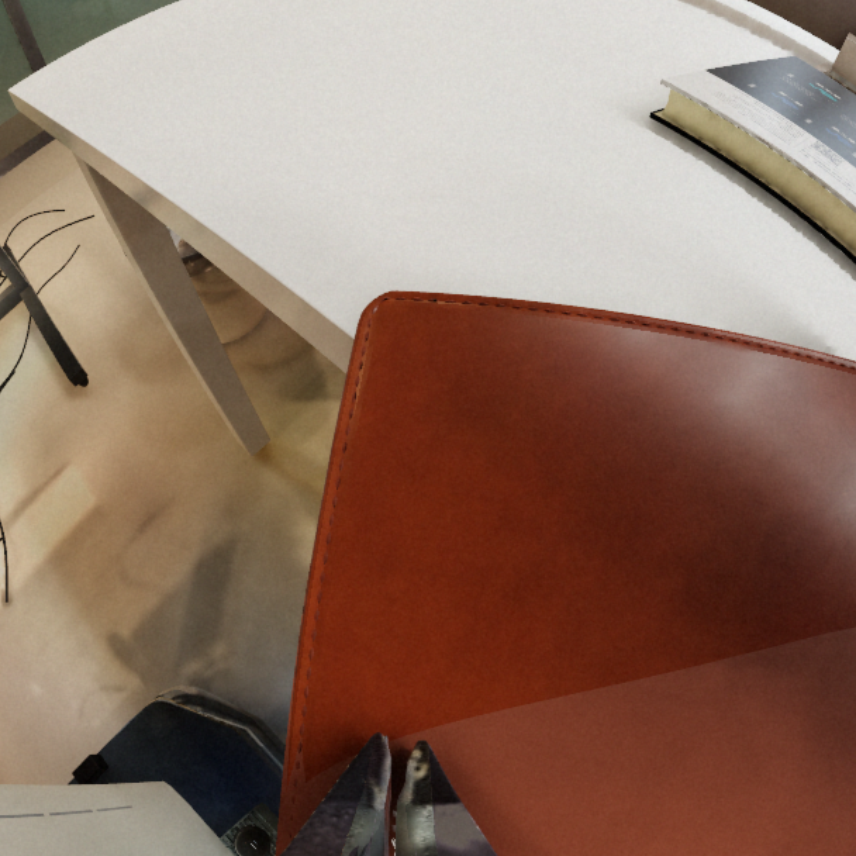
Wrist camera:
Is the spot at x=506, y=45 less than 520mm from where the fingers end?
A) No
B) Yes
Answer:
B) Yes
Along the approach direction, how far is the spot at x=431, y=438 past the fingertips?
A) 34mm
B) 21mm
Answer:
A) 34mm
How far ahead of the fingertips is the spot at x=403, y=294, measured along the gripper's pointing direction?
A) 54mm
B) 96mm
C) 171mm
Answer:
A) 54mm
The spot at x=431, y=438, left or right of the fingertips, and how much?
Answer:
right by 6mm
